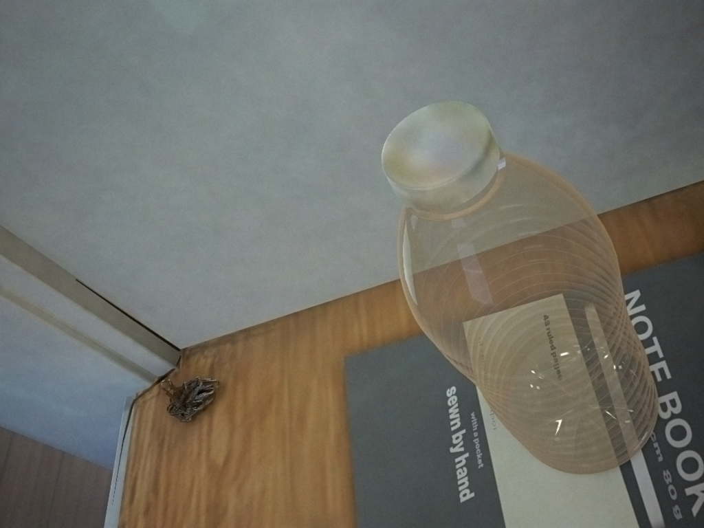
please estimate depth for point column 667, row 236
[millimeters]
approx. 340 millimetres
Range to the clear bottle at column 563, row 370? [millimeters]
approx. 198 millimetres
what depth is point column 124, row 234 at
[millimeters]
approx. 345 millimetres
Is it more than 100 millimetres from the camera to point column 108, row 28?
yes
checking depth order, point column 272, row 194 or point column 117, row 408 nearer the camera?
point column 272, row 194
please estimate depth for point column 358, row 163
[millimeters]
approx. 317 millimetres
